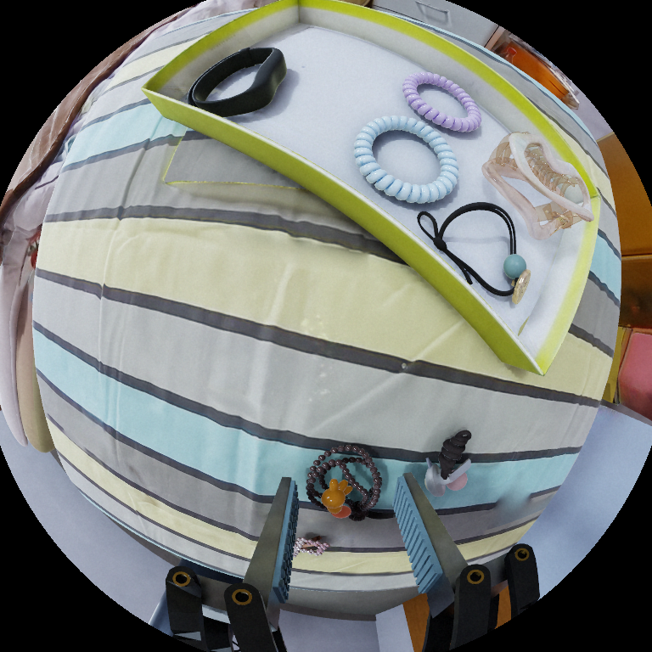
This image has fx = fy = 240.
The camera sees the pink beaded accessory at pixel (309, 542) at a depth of 118 mm.
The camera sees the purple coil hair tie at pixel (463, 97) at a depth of 86 mm.
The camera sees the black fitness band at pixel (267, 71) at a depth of 75 mm.
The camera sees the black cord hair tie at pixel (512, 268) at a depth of 96 mm.
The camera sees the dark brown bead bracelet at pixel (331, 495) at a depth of 101 mm.
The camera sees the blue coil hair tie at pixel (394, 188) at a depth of 94 mm.
